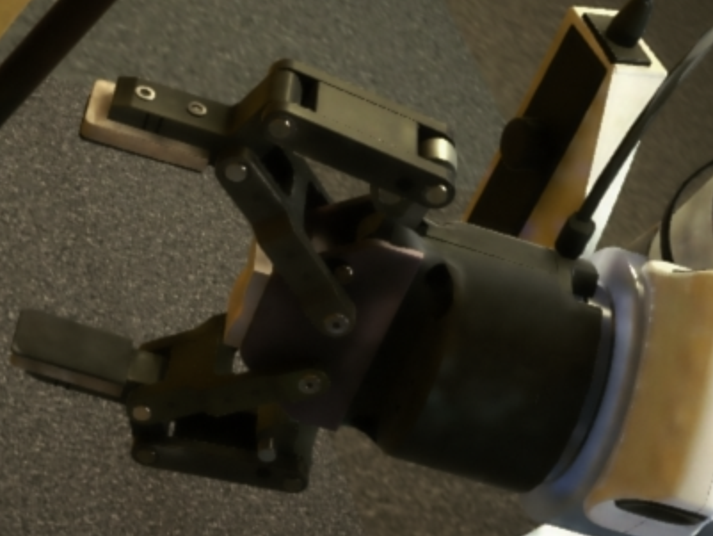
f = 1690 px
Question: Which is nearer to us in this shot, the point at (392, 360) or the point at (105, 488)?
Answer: the point at (392, 360)

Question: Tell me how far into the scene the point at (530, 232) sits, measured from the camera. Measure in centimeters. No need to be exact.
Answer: approximately 57 cm

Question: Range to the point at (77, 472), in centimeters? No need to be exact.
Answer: approximately 200 cm

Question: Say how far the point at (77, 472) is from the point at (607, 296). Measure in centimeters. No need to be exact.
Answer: approximately 155 cm

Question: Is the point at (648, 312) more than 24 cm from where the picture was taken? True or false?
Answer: true

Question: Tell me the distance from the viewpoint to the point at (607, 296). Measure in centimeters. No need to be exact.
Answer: approximately 51 cm

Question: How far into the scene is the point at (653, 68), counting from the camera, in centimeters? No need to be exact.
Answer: approximately 54 cm

